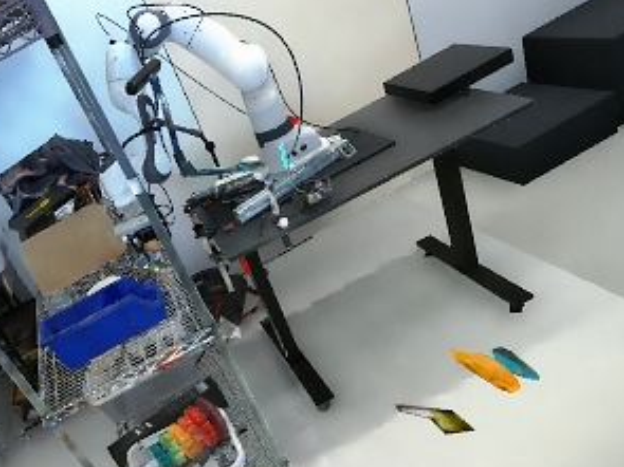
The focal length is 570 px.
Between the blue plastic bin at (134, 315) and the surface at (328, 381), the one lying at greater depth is the surface at (328, 381).
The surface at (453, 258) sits 8.3 ft from the camera.
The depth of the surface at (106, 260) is 6.7 ft.
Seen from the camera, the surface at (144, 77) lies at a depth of 4.6 ft.
